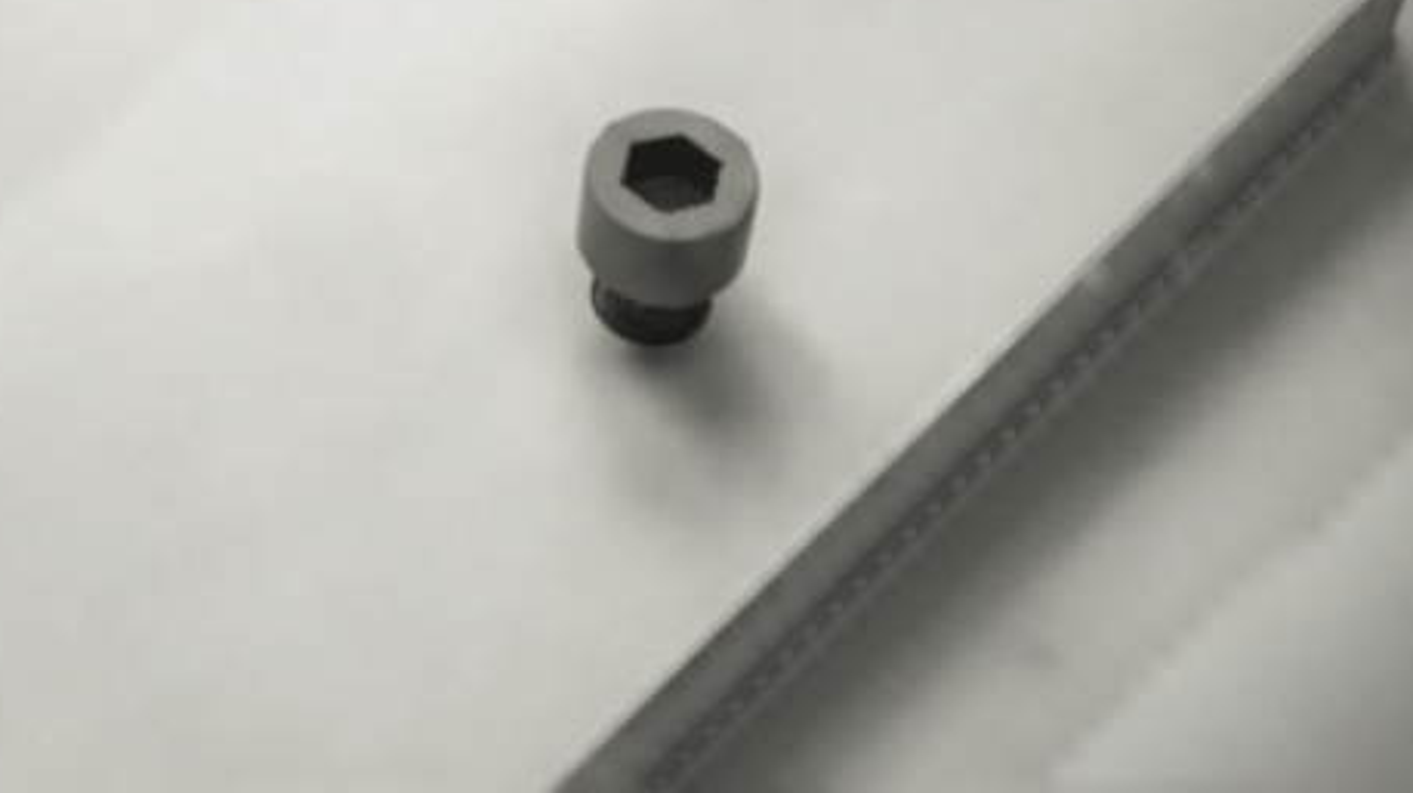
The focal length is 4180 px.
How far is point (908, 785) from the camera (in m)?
0.305
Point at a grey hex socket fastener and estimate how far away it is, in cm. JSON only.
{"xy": [677, 171], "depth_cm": 31.2}
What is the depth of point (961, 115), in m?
0.332
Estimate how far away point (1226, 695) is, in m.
0.312
